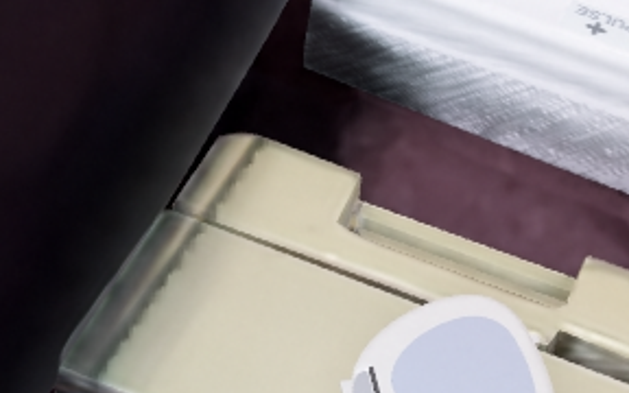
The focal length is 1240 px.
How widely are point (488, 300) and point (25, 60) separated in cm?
8.6

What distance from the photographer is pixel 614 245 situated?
0.261 meters

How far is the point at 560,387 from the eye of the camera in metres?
0.200

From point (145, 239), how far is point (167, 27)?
40 millimetres

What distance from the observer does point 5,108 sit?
0.556 feet

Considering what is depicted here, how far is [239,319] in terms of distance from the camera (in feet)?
0.676

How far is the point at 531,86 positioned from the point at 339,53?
0.153 feet

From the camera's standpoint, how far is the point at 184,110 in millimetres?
210

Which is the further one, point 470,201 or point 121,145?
point 470,201

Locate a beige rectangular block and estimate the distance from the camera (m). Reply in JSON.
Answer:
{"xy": [236, 315], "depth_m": 0.207}

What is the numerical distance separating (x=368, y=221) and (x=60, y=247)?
7.1 cm

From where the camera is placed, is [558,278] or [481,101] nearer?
[558,278]

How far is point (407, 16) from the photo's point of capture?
25.4 centimetres

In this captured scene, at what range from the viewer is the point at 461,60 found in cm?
25.5

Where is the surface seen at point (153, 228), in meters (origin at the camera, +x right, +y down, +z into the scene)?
(-0.029, 0.006, 0.220)

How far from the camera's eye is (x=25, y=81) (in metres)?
0.173

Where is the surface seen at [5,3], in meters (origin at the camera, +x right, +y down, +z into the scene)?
(-0.042, -0.026, 0.172)

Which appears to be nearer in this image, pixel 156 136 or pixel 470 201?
pixel 156 136
